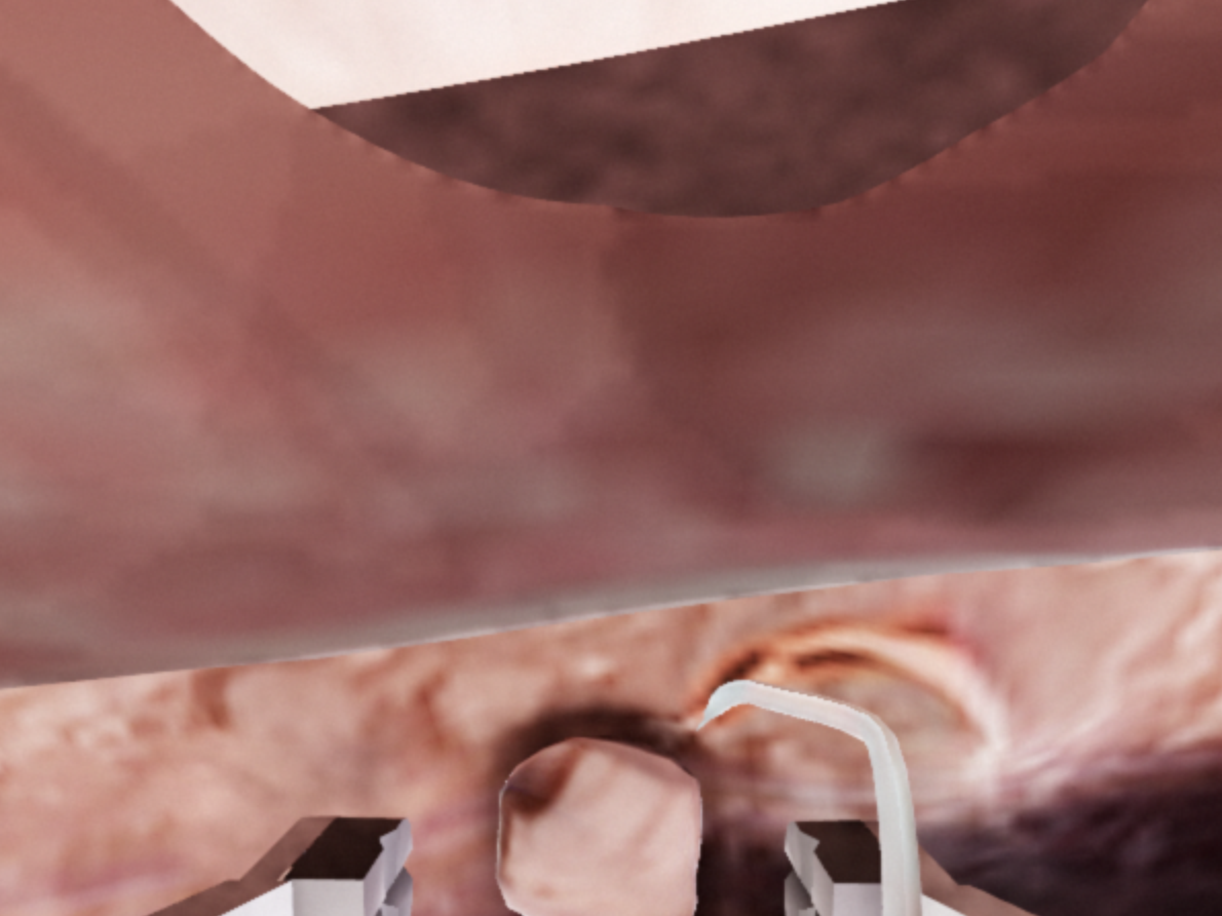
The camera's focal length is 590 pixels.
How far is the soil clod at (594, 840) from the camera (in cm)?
9.4
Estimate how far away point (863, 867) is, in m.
0.071
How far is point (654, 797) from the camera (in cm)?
9.0
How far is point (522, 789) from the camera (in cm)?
9.0
